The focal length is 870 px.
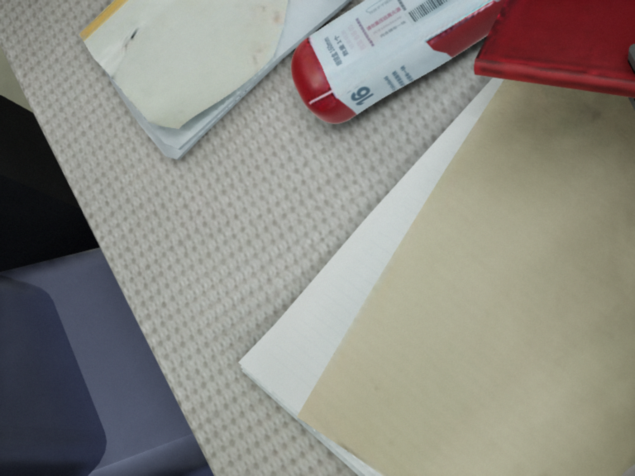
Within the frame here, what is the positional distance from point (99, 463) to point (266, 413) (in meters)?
0.264

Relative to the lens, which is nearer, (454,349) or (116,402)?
(454,349)

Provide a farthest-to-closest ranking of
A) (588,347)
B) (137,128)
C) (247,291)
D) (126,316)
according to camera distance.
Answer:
(126,316)
(137,128)
(247,291)
(588,347)

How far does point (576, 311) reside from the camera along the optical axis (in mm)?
497

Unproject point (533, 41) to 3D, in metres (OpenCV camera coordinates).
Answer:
(0.106, -0.096, 0.427)

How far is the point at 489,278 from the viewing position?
519 millimetres

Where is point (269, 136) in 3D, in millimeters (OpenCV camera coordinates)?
(-34, -71, 611)

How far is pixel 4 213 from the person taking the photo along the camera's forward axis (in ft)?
2.881

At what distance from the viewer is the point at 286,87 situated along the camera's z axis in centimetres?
61.5

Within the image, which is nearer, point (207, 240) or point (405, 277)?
point (405, 277)

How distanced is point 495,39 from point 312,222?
0.647ft

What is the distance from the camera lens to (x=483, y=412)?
0.502 metres

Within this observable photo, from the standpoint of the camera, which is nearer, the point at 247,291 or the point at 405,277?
the point at 405,277

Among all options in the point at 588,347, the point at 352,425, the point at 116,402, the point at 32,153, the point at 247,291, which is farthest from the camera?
the point at 32,153

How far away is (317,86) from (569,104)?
0.508 ft

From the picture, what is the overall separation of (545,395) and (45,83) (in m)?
0.457

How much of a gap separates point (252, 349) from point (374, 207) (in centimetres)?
12.2

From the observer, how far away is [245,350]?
0.579 metres

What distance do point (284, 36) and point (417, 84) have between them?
0.344 ft

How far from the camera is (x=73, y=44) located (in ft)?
2.288

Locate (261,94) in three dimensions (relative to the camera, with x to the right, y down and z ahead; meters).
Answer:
(-0.040, -0.102, 0.621)

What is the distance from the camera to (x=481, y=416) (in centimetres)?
50.2

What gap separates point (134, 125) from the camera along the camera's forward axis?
656mm
